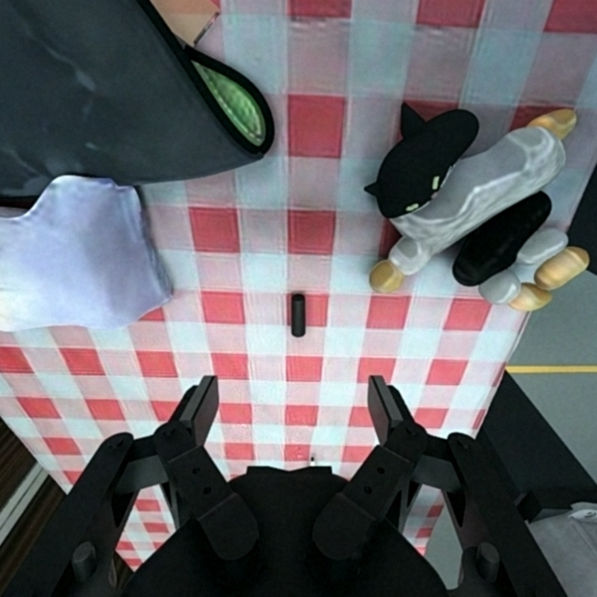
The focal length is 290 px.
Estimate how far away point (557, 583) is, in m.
0.073
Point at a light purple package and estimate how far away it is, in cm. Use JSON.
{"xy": [74, 241], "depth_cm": 20.5}
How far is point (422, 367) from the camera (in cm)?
33.0
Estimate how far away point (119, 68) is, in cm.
18.0
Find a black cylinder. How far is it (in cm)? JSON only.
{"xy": [300, 298], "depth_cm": 27.4}
